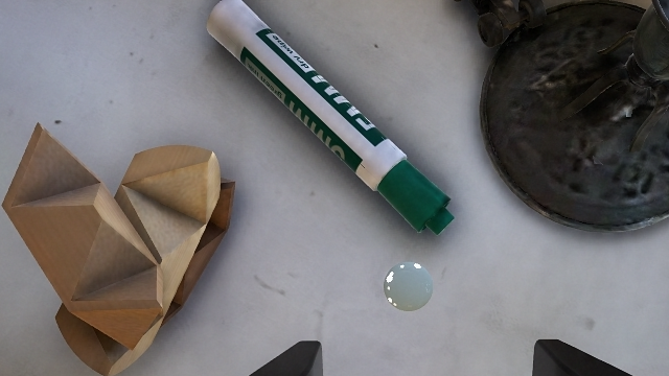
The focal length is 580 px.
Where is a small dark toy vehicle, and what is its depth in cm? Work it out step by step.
Position in the image: (527, 12)
Edges: (476, 24), (542, 24)
Size in pixels = 542 - 476 = 66 px
Real size: about 2.5 cm
Depth = focal length * real size / size in pixels = 580 * 2.5 / 66 = 22.0 cm
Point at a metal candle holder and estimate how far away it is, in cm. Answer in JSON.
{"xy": [555, 120], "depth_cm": 21.3}
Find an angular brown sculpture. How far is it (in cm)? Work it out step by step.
Position in the image: (99, 261)
Edges: (23, 154), (144, 333)
Size in pixels = sqrt((144 - 23)^2 + (333 - 154)^2) = 216 px
Real size: about 5.9 cm
Depth = focal length * real size / size in pixels = 580 * 5.9 / 216 = 15.8 cm
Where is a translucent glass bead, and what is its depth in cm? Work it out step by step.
Position in the image: (414, 285)
Edges: (383, 286), (432, 286)
Size in pixels = 432 - 383 = 49 px
Real size: about 1.8 cm
Depth = focal length * real size / size in pixels = 580 * 1.8 / 49 = 21.3 cm
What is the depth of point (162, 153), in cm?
18.2
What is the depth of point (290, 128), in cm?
23.0
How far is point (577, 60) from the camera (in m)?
0.214
